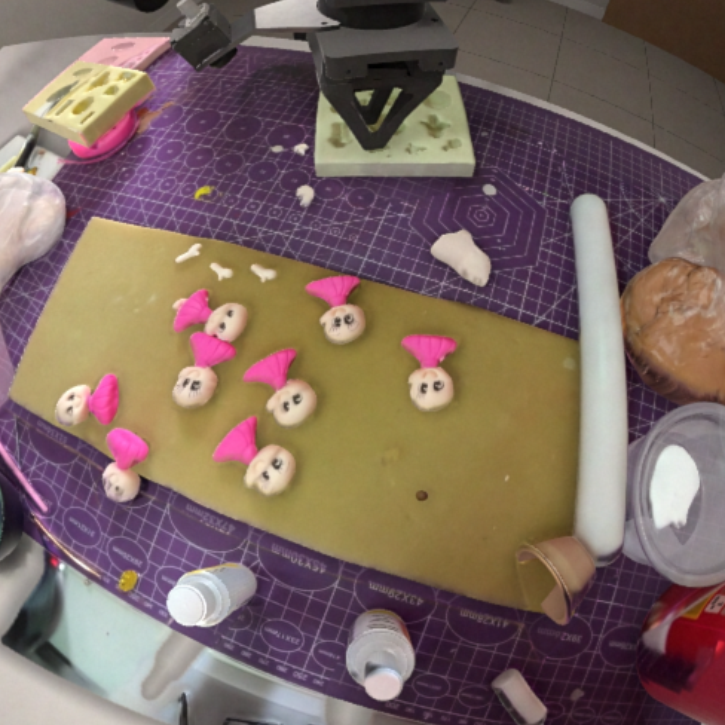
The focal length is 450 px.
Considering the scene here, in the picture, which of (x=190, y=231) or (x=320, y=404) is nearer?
(x=320, y=404)

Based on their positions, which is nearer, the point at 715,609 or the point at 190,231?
the point at 715,609

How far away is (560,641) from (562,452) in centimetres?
10.7

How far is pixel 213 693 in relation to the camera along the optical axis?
19.0 cm

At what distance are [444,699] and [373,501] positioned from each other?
0.117 meters

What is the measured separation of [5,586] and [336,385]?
0.262 metres

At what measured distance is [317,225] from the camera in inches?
11.00

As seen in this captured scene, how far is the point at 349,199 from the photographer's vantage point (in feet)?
0.939

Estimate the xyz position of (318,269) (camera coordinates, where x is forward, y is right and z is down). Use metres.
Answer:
(0.260, -0.026, -0.055)

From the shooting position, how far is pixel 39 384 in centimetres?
23.5

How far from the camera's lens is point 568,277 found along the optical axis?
10.42 inches

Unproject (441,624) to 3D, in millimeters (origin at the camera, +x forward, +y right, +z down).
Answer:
(201, 40, 135)

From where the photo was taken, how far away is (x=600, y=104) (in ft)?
4.523

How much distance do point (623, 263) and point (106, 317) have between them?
34.3cm

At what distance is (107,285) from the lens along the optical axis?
0.256m

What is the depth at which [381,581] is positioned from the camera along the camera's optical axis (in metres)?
0.210

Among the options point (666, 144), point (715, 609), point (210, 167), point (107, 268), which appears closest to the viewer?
point (715, 609)
